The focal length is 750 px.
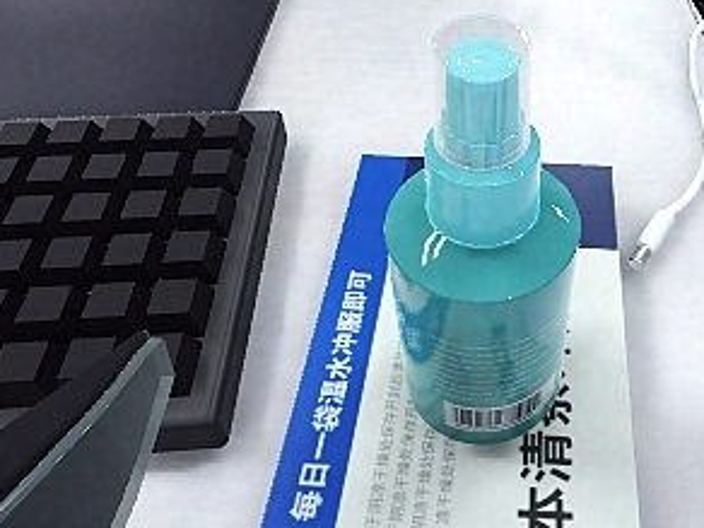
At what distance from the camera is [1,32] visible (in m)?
0.40

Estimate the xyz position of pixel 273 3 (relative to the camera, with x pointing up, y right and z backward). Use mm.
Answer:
(137, -41, -394)

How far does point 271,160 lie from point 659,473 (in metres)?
0.18

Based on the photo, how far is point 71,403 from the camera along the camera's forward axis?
10.3 cm

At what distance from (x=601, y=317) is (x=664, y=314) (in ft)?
0.12

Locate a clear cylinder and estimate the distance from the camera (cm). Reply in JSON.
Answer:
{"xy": [471, 80], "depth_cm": 13.1}

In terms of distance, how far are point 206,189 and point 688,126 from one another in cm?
20.5

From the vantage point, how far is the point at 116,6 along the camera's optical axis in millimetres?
405

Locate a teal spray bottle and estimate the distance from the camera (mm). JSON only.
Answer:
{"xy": [485, 379], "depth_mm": 186}

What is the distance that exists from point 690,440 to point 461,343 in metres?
0.10

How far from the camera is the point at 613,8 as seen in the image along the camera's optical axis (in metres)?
0.37

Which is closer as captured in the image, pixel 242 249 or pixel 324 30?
pixel 242 249

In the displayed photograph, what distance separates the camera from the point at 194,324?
0.830 ft

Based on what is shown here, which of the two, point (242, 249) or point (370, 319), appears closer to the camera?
point (370, 319)

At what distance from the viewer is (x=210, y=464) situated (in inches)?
9.85

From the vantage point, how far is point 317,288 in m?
0.28

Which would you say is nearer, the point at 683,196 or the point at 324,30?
the point at 683,196

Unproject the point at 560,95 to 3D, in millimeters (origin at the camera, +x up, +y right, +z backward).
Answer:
(79, 97, -333)

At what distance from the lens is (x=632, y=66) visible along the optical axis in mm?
340
